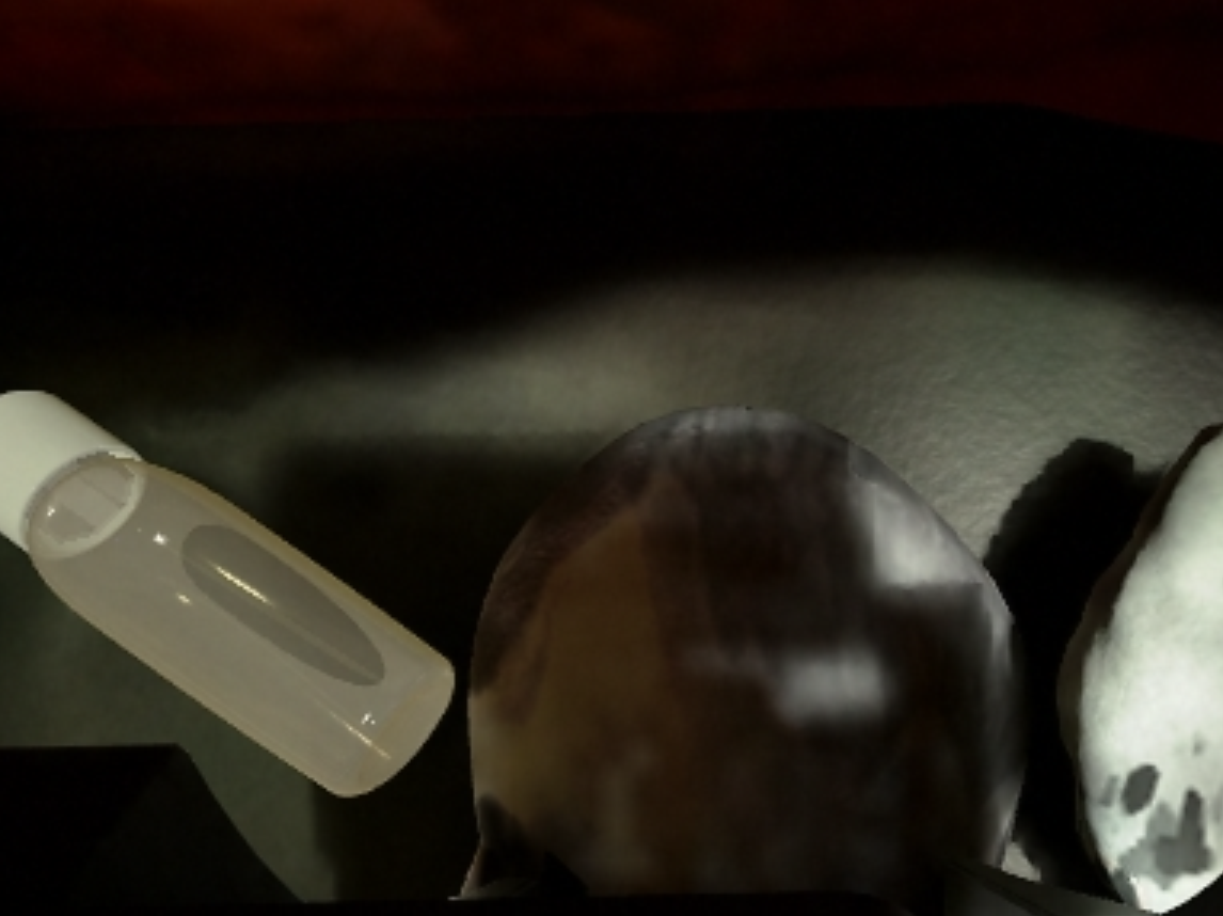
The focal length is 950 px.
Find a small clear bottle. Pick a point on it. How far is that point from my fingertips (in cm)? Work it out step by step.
Where the fingertips would meet: pixel (739, 870), depth ≈ 15.8 cm
Small clear bottle: pixel (161, 597), depth ≈ 15.1 cm
Ahead = object depth - fingertip depth = 15.1 - 15.8 = -0.7 cm
Right of the fingertips ≈ -9.2 cm
Down from the fingertips ≈ -4.6 cm
Distance = sqrt(ahead^2 + right^2 + down^2) = sqrt((-0.7)^2 + (-9.2)^2 + (-4.6)^2) = 10.3 cm
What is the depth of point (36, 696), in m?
0.188
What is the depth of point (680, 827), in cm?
12.3
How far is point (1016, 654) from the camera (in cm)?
14.8
